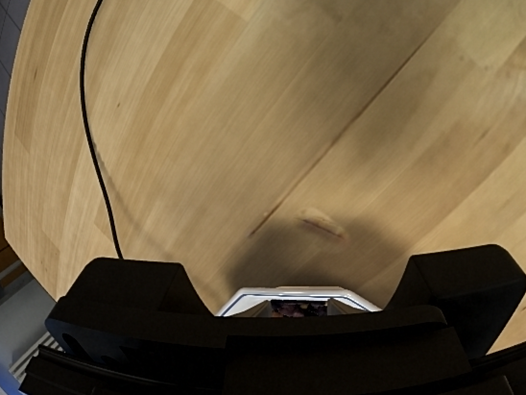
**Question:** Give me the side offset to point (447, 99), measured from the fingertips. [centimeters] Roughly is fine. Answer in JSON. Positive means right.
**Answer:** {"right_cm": 9}

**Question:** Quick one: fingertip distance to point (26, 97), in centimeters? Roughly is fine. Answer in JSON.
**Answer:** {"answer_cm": 36}

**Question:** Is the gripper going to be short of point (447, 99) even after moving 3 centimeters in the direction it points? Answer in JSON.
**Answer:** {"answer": true}

